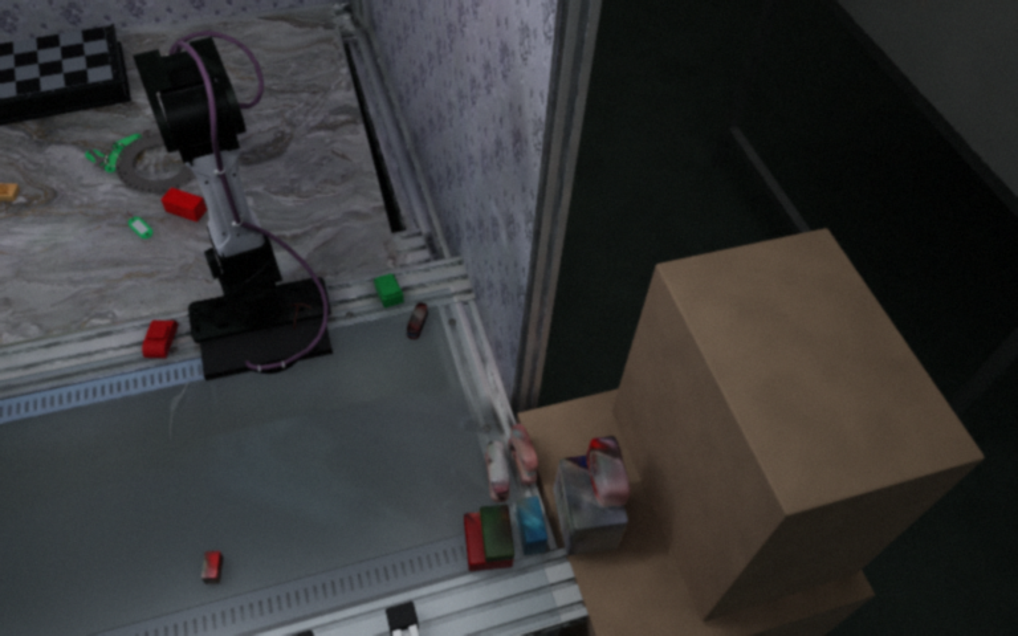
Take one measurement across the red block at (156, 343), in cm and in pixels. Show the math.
Physical size ≈ 5.9 cm
Endpoints: (152, 357), (165, 320)
Size in pixels = sqrt((165 - 152)^2 + (357 - 320)^2) = 39 px
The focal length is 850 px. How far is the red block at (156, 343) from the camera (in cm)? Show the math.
Distance = focal length * physical size / size in pixels = 850 * 5.9 / 39 = 128.6 cm
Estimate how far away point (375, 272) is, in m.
1.34
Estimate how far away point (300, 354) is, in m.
1.21
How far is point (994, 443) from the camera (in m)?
2.12
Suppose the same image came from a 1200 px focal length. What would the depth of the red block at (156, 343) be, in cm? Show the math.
Distance = focal length * physical size / size in pixels = 1200 * 5.9 / 39 = 181.5 cm
